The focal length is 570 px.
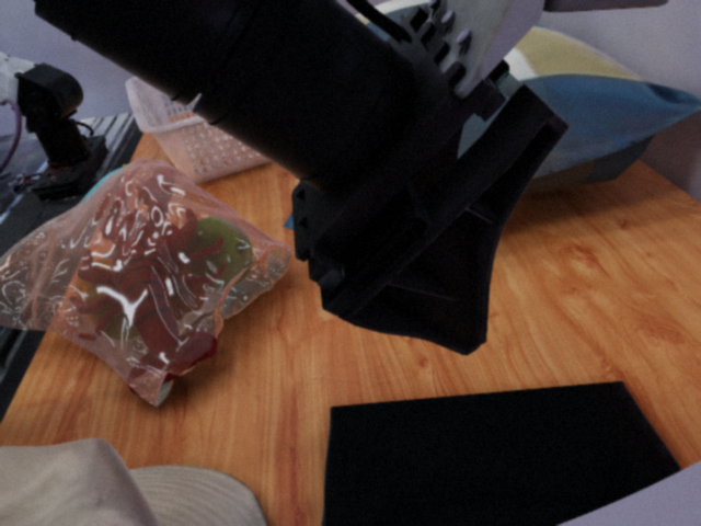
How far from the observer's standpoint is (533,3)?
0.157m

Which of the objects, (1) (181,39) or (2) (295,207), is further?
(2) (295,207)

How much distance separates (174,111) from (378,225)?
3.753 feet

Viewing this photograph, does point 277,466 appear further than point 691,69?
No

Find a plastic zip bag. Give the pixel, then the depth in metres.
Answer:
(150, 244), 0.514 metres

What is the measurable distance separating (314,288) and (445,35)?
41.0 cm

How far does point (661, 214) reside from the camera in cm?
59.7

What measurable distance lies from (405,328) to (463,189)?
2.76 inches

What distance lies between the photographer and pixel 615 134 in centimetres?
56.7

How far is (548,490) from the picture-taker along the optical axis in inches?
13.70

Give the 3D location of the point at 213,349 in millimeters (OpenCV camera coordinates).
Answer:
(-118, 74, 489)

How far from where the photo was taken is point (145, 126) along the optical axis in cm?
77.2

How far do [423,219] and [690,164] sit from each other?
55.2 centimetres

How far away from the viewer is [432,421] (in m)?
0.411

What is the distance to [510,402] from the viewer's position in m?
0.415

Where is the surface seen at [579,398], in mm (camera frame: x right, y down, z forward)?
(164, 97, 408)

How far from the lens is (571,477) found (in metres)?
0.353

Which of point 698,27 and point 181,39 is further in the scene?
point 698,27
